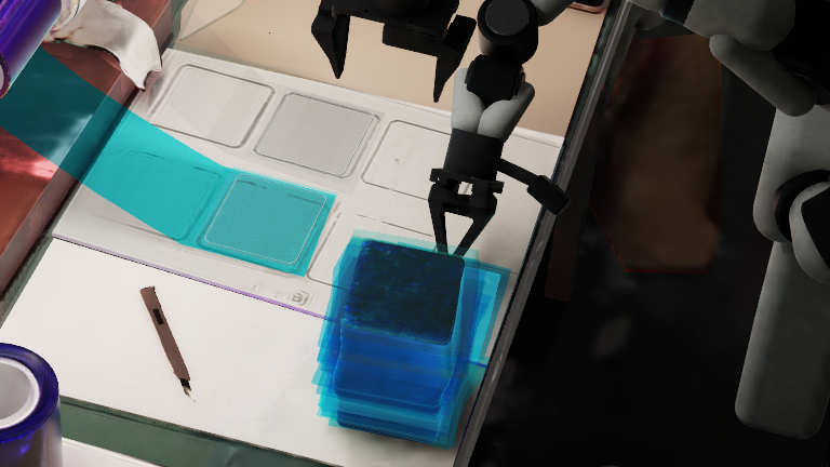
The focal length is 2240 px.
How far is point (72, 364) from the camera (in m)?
2.275
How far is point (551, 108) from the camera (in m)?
2.614
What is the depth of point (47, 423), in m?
2.005
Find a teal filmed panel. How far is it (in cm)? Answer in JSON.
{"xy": [290, 231], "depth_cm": 242.1}
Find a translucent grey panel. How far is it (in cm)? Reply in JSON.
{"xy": [303, 128], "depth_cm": 254.4}
